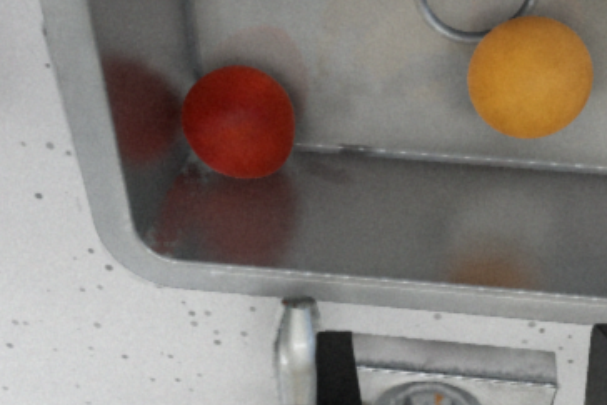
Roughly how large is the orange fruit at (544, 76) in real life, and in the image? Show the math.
Real size: about 4.1 cm
Opposite edges: (466, 76), (593, 76)
Size in pixels = 593 - 466 = 127 px
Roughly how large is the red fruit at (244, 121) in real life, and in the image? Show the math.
Real size: about 4.2 cm
Opposite edges: (182, 121), (295, 121)
Size in pixels = 295 - 182 = 113 px
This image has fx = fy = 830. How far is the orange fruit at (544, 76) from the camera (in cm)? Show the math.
Depth = focal length * real size / size in pixels = 830 * 4.1 / 127 = 26.8 cm
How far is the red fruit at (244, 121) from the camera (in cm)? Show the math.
Depth = focal length * real size / size in pixels = 830 * 4.2 / 113 = 30.8 cm
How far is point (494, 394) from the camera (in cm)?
30.5
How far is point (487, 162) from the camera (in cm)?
33.4
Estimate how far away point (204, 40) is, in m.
0.31
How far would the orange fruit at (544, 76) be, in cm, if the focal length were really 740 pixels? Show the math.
Depth = focal length * real size / size in pixels = 740 * 4.1 / 127 = 23.9 cm
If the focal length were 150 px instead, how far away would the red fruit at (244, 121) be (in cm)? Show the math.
Depth = focal length * real size / size in pixels = 150 * 4.2 / 113 = 5.6 cm
